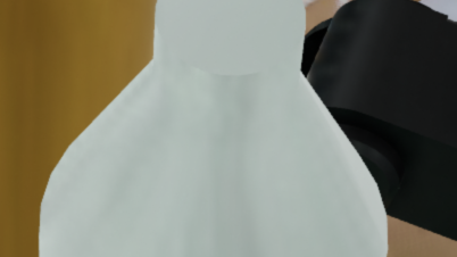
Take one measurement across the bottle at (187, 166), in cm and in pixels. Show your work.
Physical span ≈ 6.3 cm
Edges: (55, 166), (365, 166)
Apparent span = 365 - 55 = 310 px
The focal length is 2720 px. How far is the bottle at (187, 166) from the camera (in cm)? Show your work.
Depth = focal length * physical span / apparent span = 2720 * 6.3 / 310 = 55.3 cm
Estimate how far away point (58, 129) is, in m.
0.609
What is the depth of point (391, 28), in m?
1.029
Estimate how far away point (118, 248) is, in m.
0.533
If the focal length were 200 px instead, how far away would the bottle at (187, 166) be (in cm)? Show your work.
Depth = focal length * physical span / apparent span = 200 * 6.3 / 310 = 4.1 cm
